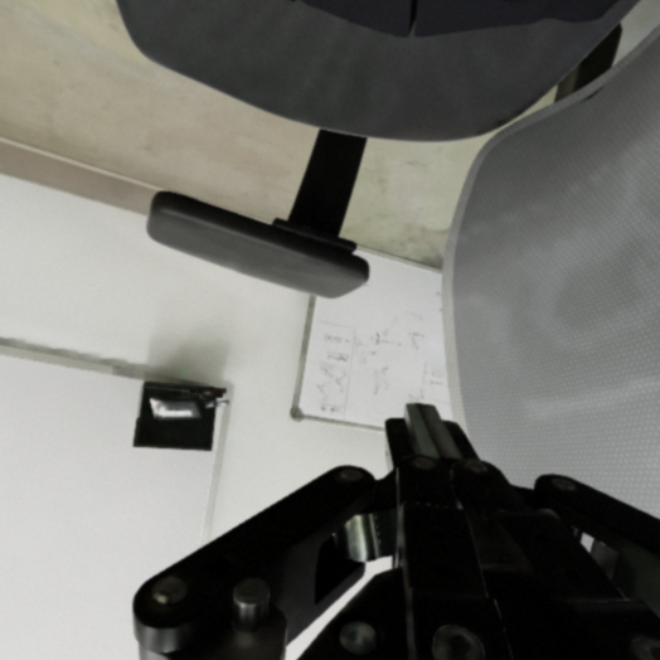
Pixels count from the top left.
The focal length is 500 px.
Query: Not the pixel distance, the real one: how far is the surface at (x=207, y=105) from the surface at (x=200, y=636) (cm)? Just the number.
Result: 120.9
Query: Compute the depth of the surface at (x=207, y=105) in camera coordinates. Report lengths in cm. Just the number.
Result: 112.7
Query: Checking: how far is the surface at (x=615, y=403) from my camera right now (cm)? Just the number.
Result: 31.9
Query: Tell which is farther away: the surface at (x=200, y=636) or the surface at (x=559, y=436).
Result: surface at (x=559, y=436)
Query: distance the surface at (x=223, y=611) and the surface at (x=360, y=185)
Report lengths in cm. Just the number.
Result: 134.2
